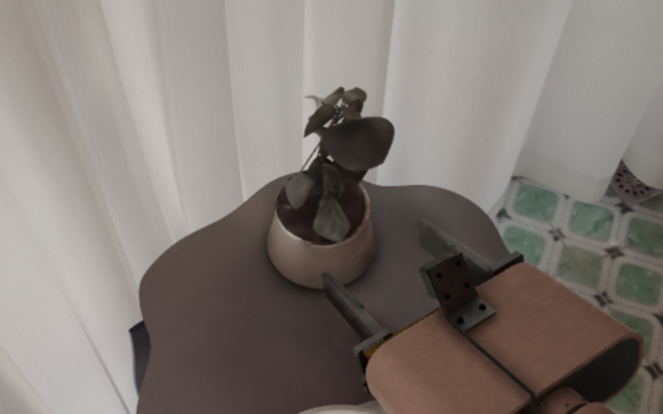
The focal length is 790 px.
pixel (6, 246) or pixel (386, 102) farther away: pixel (386, 102)
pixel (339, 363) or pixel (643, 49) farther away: pixel (643, 49)
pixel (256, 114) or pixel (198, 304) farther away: pixel (256, 114)
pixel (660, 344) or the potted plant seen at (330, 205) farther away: pixel (660, 344)
